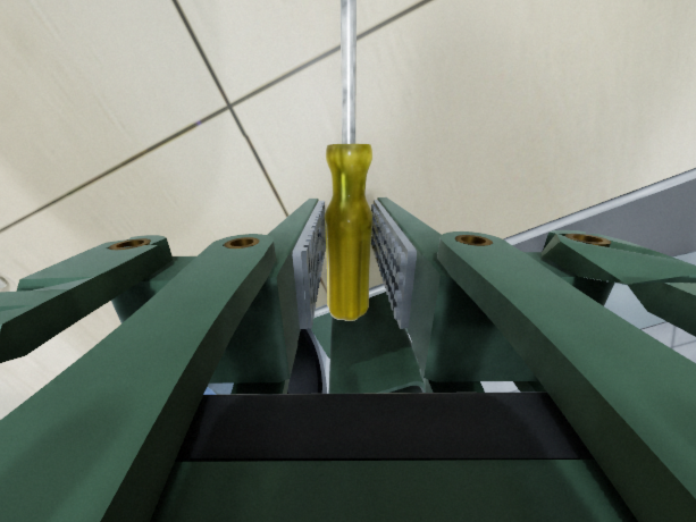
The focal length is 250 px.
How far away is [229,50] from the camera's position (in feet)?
0.48

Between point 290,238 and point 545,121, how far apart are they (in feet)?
0.66

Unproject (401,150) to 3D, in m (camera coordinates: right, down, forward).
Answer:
(0.036, -0.077, 0.173)

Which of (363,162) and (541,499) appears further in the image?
(363,162)

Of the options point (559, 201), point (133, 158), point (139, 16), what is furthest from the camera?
point (559, 201)

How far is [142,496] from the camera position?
0.042 ft

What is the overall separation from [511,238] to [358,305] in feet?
0.51

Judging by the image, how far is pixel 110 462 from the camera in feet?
0.04

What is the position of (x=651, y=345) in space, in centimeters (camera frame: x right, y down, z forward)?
(2.4, 0.7, 2.0)

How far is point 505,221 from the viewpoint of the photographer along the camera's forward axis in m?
0.20

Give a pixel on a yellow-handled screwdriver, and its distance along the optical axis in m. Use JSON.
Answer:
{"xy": [342, 243], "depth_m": 0.109}

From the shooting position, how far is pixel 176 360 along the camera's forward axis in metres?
0.02

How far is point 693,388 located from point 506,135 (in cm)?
20.0

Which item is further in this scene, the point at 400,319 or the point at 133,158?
the point at 133,158

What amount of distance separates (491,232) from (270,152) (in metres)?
0.18

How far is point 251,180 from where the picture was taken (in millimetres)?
177

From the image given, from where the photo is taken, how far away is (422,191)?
184 millimetres

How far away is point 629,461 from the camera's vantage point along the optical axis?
1.4 centimetres
